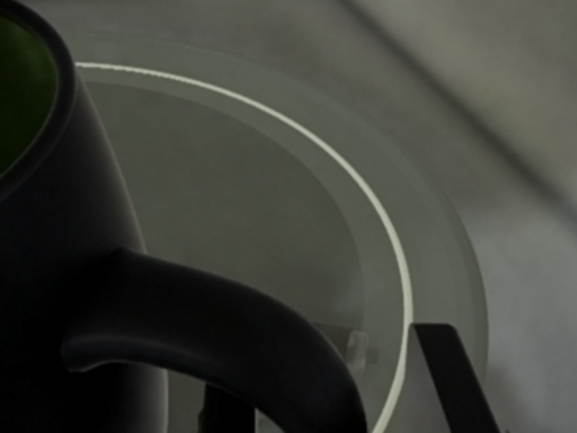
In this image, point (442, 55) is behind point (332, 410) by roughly 217 millimetres.
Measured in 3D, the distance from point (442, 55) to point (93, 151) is 233 millimetres.
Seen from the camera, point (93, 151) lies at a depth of 121 millimetres.
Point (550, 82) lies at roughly 277 millimetres from the camera.
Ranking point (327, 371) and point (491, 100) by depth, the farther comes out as point (491, 100).
